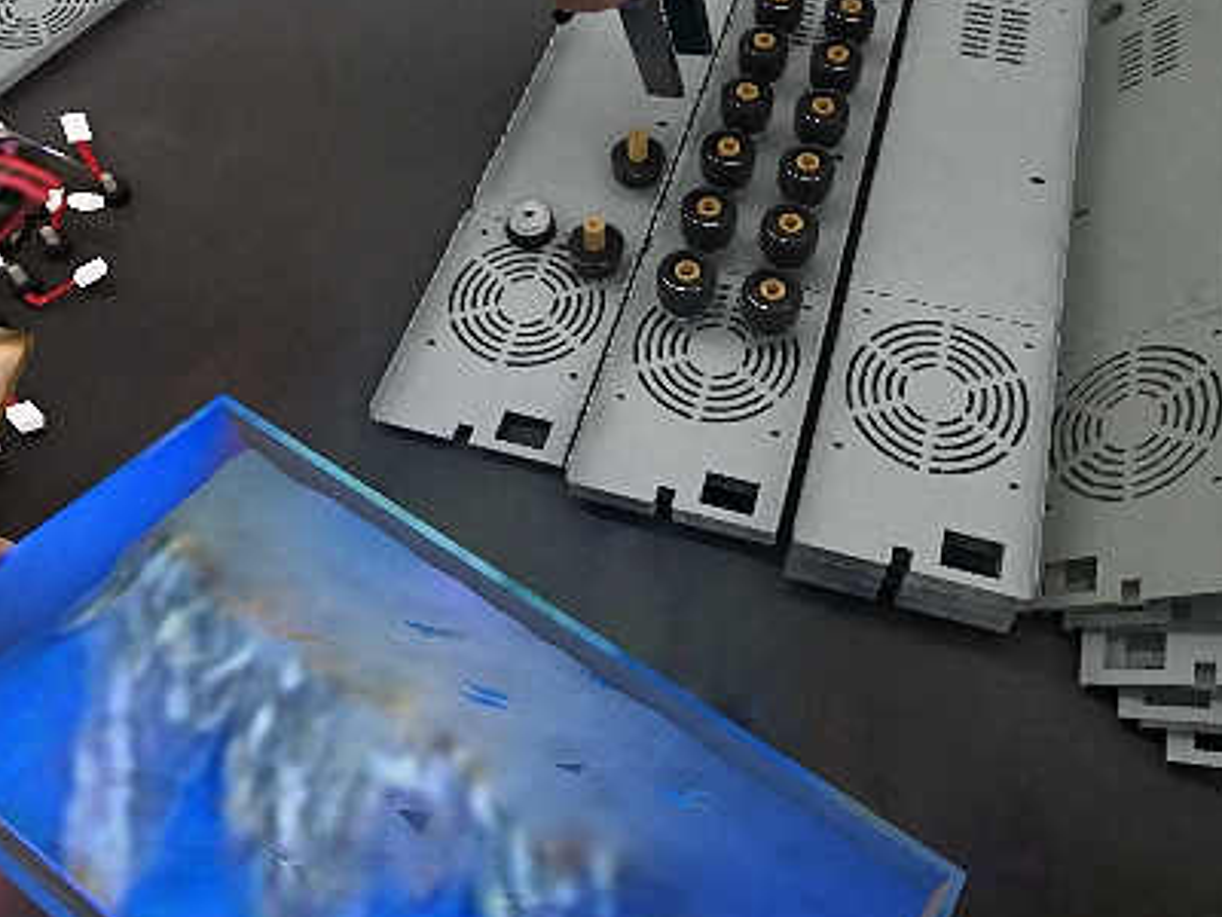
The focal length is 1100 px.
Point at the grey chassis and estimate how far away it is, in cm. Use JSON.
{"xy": [572, 71], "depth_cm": 70.3}
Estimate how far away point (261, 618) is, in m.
0.45
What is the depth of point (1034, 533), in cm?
47.9
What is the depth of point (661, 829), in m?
0.40
